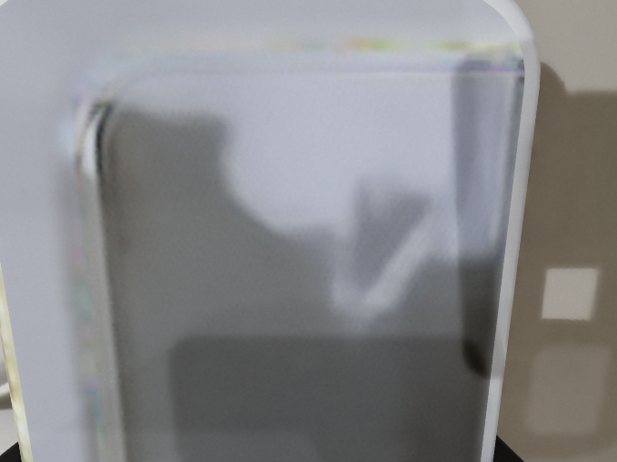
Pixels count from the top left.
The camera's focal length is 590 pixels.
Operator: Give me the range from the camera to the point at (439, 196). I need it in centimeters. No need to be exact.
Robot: I'd say 8 centimeters.
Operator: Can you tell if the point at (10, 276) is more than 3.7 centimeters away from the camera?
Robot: Yes.
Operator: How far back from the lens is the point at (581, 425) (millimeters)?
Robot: 181 millimeters or so.
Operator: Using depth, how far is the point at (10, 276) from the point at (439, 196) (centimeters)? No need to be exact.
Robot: I get 6 centimeters.
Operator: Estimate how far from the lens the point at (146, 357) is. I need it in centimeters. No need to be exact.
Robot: Estimated at 8 centimeters.
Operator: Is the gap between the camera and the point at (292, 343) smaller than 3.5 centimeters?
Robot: No.
